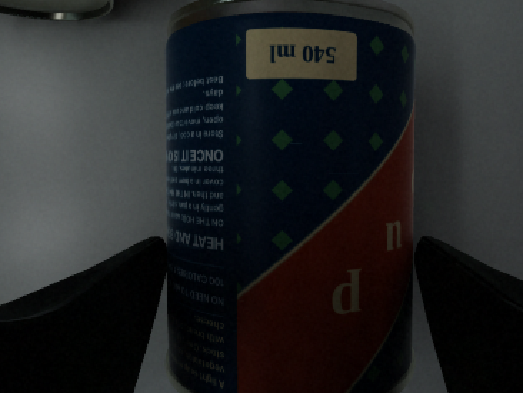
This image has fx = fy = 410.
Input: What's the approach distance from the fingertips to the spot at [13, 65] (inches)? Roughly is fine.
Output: 3 inches or so.
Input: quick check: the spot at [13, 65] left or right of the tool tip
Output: The spot at [13, 65]? left.
